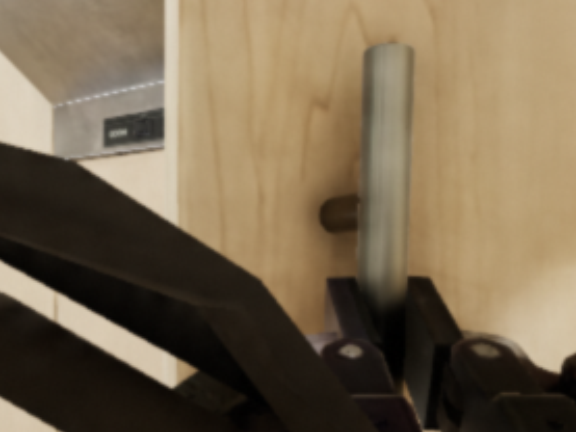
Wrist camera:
depth to the spot at pixel column 556, row 337: 0.215 m
z offset the spot at pixel column 25, row 32 from the spot at pixel column 437, row 308: 0.500 m
the spot at pixel column 312, row 86 camera range: 0.189 m
viewer distance to the spot at pixel column 219, row 167: 0.179 m
